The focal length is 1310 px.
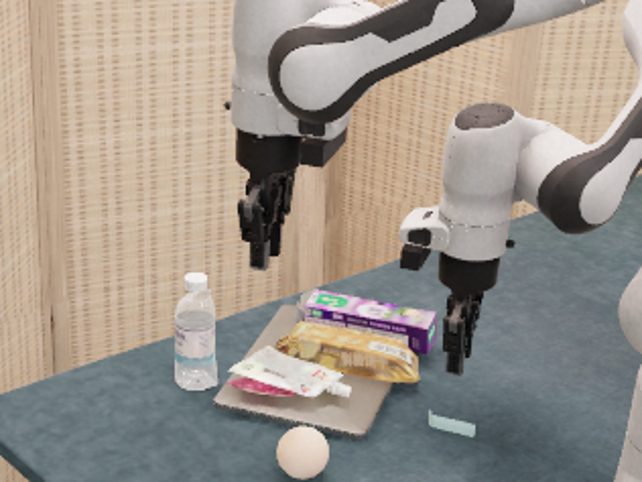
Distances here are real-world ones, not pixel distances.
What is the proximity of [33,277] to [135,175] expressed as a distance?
0.271 m

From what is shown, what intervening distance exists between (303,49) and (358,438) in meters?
0.588

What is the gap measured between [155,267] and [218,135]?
11.56 inches

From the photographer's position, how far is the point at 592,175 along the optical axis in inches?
59.32

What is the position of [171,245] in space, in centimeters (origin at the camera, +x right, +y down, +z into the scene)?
(-29.5, 0.8, 260.1)

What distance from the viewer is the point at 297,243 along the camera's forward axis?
273.0 cm

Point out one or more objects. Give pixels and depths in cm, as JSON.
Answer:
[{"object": "clear plastic water bottle", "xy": [202, 344], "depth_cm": 174.4}]

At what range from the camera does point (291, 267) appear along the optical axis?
2748mm

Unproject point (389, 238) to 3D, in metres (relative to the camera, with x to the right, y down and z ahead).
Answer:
(0.163, -0.004, 3.152)

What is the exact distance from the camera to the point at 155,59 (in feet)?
7.955

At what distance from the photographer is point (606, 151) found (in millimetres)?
1515

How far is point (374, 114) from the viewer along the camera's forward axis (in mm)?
3062

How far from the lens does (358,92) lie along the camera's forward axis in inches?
51.34

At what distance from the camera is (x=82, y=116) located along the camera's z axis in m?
2.409
